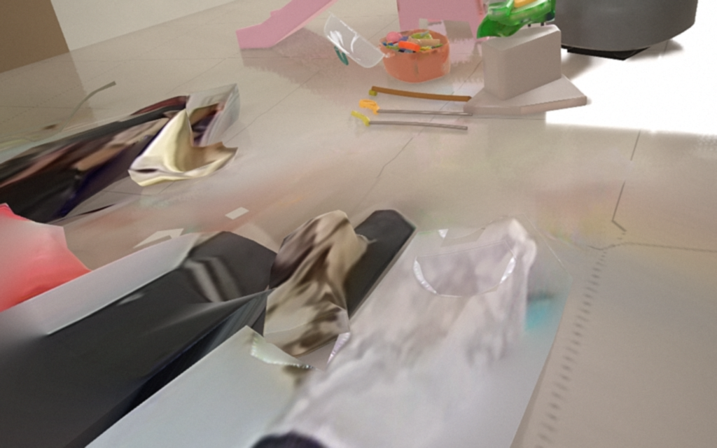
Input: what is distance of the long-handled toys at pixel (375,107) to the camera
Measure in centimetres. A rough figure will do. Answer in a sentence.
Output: From the lens, the long-handled toys at pixel (375,107) is about 279cm away.
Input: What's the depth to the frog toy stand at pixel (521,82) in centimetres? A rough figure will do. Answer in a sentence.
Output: The frog toy stand at pixel (521,82) lies at roughly 260cm from the camera.
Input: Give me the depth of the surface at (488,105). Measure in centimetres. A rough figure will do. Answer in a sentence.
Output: The surface at (488,105) lies at roughly 258cm from the camera.
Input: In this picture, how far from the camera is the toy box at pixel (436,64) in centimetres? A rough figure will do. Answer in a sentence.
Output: The range from the camera to the toy box at pixel (436,64) is 299cm.
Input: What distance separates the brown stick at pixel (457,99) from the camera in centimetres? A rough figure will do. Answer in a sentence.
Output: The z-distance from the camera to the brown stick at pixel (457,99) is 273cm.
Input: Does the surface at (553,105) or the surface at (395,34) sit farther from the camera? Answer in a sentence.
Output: Out of the surface at (553,105) and the surface at (395,34), the one further from the camera is the surface at (395,34).
